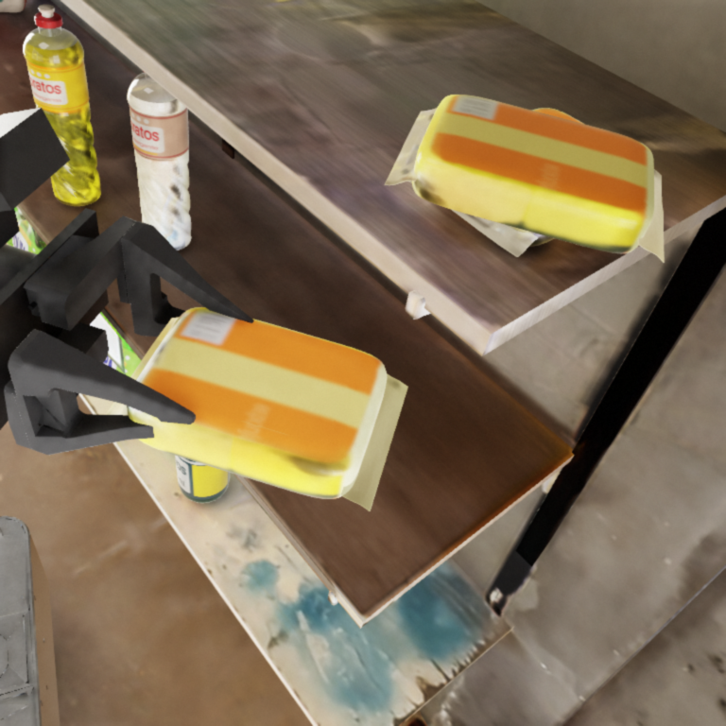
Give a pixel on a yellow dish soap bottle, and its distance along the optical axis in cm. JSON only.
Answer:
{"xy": [44, 65], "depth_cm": 79.0}

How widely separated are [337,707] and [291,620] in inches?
4.82

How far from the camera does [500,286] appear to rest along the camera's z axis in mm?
356

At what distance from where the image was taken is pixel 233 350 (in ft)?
1.169

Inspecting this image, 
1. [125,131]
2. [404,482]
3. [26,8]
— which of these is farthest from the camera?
[26,8]

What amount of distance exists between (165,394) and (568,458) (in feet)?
1.726

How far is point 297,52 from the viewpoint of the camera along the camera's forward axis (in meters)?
0.511

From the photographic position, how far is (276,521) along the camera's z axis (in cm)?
65.7

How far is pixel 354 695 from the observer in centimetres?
88.2

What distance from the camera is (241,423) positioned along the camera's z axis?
12.86 inches

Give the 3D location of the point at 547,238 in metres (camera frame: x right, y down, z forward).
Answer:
(0.099, -0.067, 0.384)

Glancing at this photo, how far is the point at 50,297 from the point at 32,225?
0.653 meters

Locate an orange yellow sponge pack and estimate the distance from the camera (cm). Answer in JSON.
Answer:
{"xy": [300, 416], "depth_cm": 33.4}

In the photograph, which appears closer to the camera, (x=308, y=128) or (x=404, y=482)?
(x=308, y=128)

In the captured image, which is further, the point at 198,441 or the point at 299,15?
the point at 299,15

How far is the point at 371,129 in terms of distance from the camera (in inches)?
17.65

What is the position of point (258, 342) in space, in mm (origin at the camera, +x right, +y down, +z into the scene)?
(-53, -10, 362)

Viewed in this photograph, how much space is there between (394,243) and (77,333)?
17.2 cm

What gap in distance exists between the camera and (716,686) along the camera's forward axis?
0.773 metres
